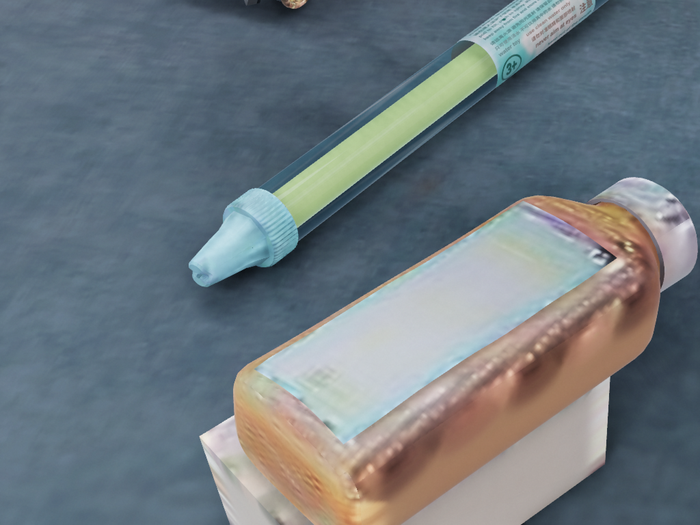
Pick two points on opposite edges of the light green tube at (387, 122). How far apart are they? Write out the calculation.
True size ≈ 2.8 cm
Opposite edges: (373, 103), (411, 153)
Size in the image = √((411 - 373)² + (153 - 103)²) = 63 px
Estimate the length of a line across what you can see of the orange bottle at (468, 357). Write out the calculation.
True size ≈ 14.3 cm
Opposite edges: (267, 479), (654, 245)
Size in the image = √((654 - 267)² + (479 - 245)²) = 452 px
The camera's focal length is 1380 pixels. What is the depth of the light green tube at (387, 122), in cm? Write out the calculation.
Distance from the camera = focal length × true size / size in the image = 1380 × 2.8 / 63 = 61.3 cm
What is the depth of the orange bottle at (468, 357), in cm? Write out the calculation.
Distance from the camera = focal length × true size / size in the image = 1380 × 14.3 / 452 = 43.7 cm
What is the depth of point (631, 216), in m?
0.453
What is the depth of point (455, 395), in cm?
39.5
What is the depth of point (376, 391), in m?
0.394
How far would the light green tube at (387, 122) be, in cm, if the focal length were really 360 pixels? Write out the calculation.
Distance from the camera = focal length × true size / size in the image = 360 × 2.8 / 63 = 16.0 cm
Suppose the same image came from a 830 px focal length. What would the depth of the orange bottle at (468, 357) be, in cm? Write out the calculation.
Distance from the camera = focal length × true size / size in the image = 830 × 14.3 / 452 = 26.3 cm
